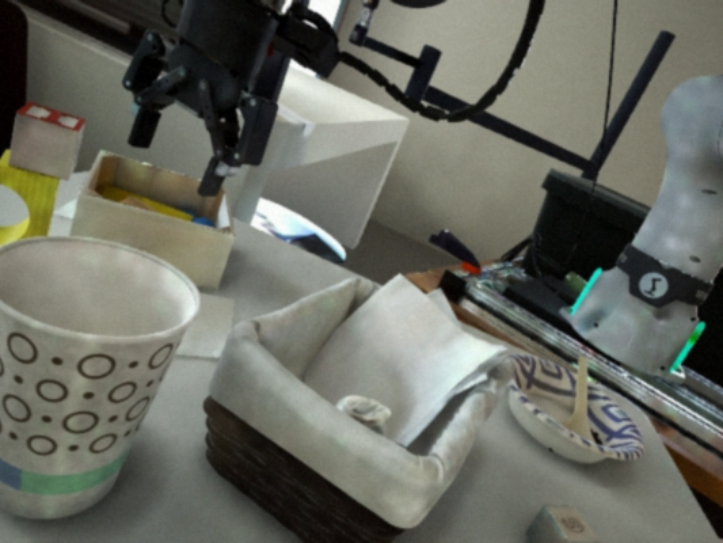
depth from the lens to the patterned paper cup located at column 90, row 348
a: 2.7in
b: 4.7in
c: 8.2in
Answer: c
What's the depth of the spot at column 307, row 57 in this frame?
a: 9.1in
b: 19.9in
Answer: b
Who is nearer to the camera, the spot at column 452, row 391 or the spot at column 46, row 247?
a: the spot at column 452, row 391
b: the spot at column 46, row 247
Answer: b
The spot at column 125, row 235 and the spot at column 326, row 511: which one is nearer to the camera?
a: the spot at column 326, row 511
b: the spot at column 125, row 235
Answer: a
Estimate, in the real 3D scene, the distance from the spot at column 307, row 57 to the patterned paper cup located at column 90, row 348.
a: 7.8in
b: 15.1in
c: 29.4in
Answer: b
